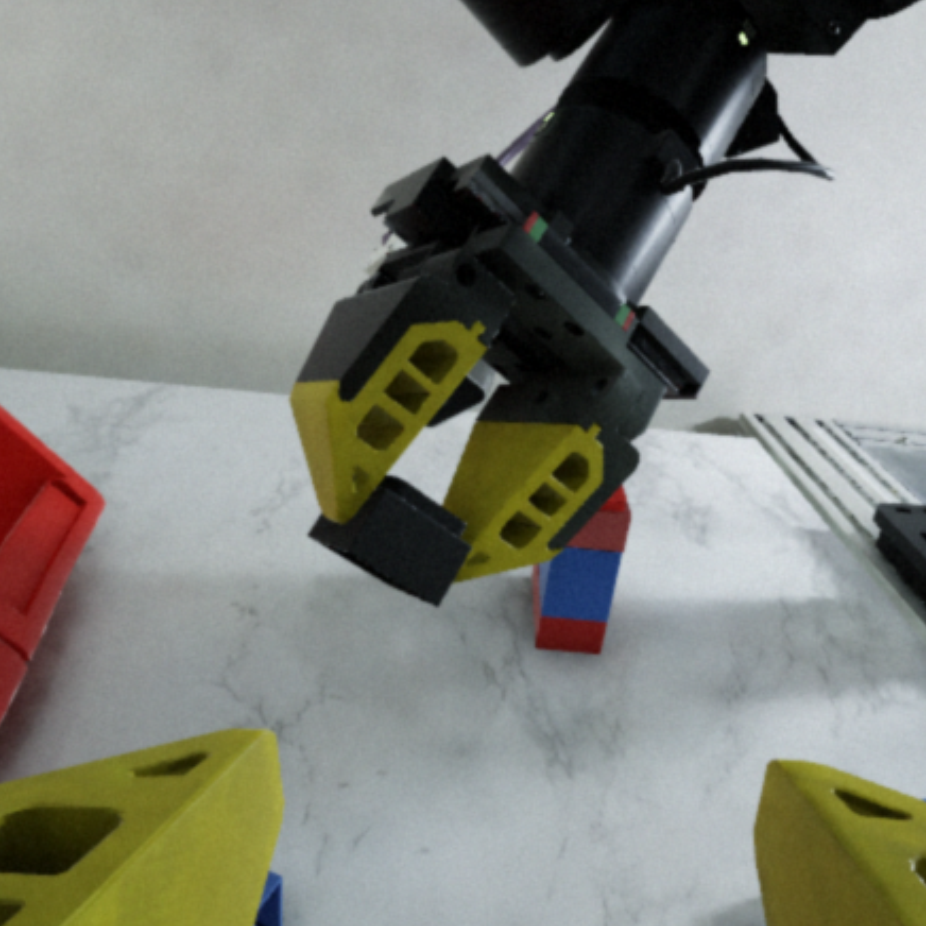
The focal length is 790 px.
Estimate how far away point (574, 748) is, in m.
0.322
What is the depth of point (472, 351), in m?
0.204
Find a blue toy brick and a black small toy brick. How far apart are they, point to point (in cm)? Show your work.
Blue toy brick: pixel (574, 587), depth ≈ 36.0 cm
Black small toy brick: pixel (410, 559), depth ≈ 20.9 cm
Difference across the image ≈ 6.0 cm
Depth difference = 36.0 - 20.9 = 15.1 cm
Straight-line distance = sqrt(difference across the image^2 + depth difference^2) = sqrt(6.0^2 + 15.1^2) = 16.2 cm
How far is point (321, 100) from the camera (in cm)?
58.5
